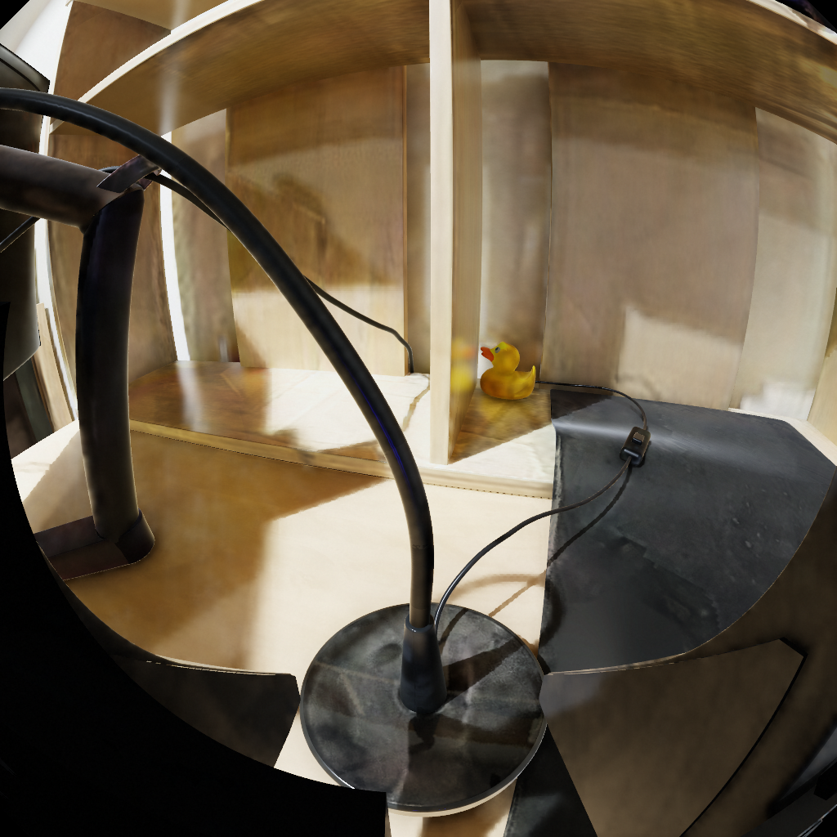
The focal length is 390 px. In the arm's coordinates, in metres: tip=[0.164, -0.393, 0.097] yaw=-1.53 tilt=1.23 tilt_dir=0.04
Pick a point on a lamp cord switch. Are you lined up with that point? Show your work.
Lamp cord switch: at (635, 447)
Going straight down, the gripper lands at: (420, 751)
Error right in the image ~ 0.190 m
Error up in the image ~ 0.214 m
Image right, in the arm's axes = (cos(yaw), sin(yaw)) = (cos(-1.53), sin(-1.53)) = (0.041, -0.999)
Image up, in the arm's axes = (-sin(yaw), cos(yaw)) = (0.999, 0.041)
Move = error right * image right + error up * image up = 0.190 * (0.041, -0.999) + 0.214 * (0.999, 0.041) = (0.222, -0.181) m
Goal = tip + move = (0.164, -0.393) + (0.222, -0.181) = (0.386, -0.574) m
Length of the move = sqrt(0.222**2 + (-0.181)**2) = 0.286 m
Lined up (within 0.02 m)? 0.286 >= 0.02, so no
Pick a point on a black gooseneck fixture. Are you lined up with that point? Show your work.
Black gooseneck fixture: at (472, 704)
Going straight down, the gripper lands at: (420, 751)
Error right in the image ~ 0.024 m
Error up in the image ~ 0.023 m
Image right, in the arm's axes = (cos(yaw), sin(yaw)) = (cos(-1.53), sin(-1.53)) = (0.041, -0.999)
Image up, in the arm's axes = (-sin(yaw), cos(yaw)) = (0.999, 0.041)
Move = error right * image right + error up * image up = 0.024 * (0.041, -0.999) + 0.023 * (0.999, 0.041) = (0.024, -0.023) m
Goal = tip + move = (0.164, -0.393) + (0.024, -0.023) = (0.188, -0.416) m
Length of the move = sqrt(0.024**2 + (-0.023)**2) = 0.033 m
Lined up (within 0.02 m)? 0.033 >= 0.02, so no
